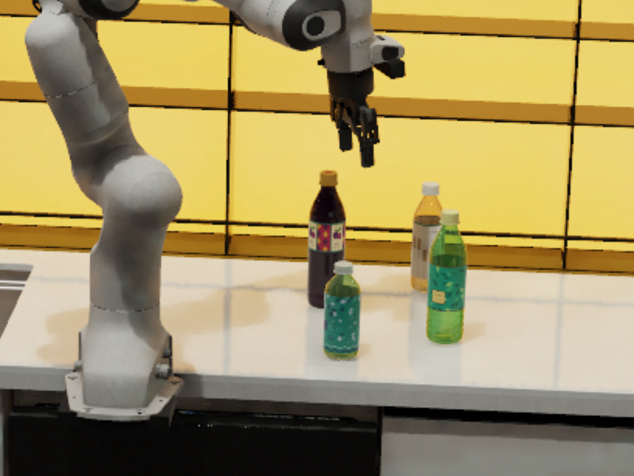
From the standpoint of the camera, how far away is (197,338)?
4.489 metres

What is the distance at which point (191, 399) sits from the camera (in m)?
4.412

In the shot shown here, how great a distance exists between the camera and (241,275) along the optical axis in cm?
479.6

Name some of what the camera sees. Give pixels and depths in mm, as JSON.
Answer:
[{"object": "green container", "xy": [343, 310], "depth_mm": 4384}]

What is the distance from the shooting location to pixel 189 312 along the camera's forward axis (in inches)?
181.42

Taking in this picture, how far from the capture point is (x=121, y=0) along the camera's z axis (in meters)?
4.007

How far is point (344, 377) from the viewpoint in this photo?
434.2 cm
